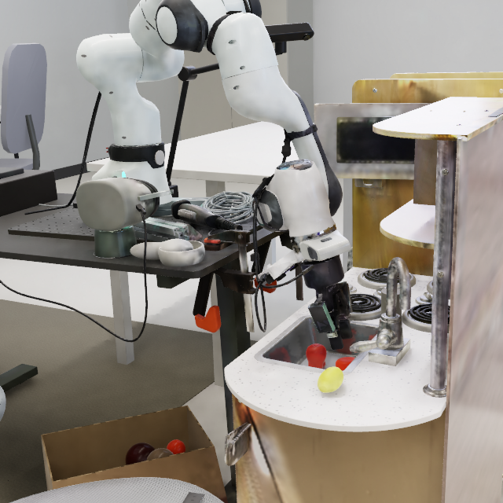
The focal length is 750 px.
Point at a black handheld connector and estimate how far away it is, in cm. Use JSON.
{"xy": [201, 215], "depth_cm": 168.7}
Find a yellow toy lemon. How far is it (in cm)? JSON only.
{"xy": [329, 376], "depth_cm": 122.0}
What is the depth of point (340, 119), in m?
1.734
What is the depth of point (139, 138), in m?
1.721
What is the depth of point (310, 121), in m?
1.446
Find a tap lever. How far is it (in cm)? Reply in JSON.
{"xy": [383, 343], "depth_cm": 130.8}
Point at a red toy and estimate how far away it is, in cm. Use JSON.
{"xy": [316, 361], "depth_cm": 145.5}
